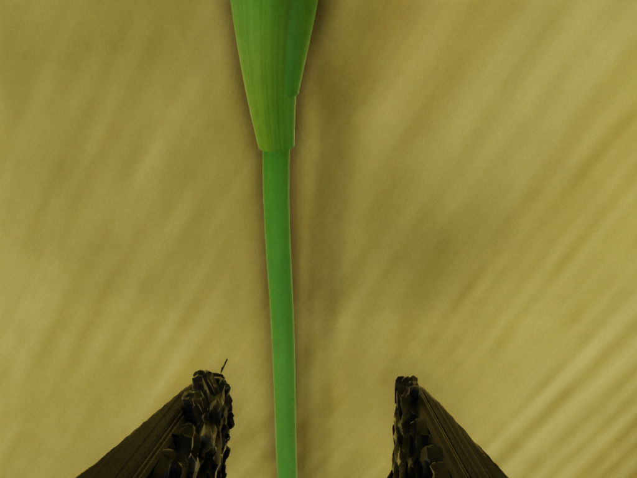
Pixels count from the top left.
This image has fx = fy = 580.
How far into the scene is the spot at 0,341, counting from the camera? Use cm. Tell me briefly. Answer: Depth: 13.4 cm.
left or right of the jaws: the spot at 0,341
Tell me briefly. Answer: Left for the spot at 0,341.
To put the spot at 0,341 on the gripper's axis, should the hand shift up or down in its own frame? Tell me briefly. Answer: You'd move down.
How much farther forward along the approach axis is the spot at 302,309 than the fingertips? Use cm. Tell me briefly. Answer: Around 3.4 cm forward.
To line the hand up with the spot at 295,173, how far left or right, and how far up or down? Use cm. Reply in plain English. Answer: 0.4 cm to the left and 2.9 cm up in the gripper frame.
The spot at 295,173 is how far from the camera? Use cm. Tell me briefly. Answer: Around 11.7 cm.
